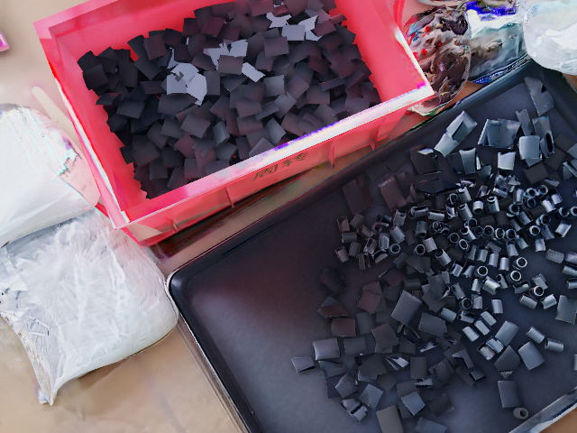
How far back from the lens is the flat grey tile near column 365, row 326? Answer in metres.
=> roughly 0.857 m
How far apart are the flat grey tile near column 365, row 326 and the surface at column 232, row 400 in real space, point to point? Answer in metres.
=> roughly 0.188 m
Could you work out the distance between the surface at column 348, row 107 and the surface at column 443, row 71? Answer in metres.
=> roughly 0.143 m
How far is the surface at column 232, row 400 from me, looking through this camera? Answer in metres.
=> roughly 0.818 m
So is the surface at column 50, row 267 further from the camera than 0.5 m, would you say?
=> yes
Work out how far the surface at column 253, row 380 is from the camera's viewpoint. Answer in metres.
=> roughly 0.849 m
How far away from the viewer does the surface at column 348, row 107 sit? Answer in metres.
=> roughly 0.855 m
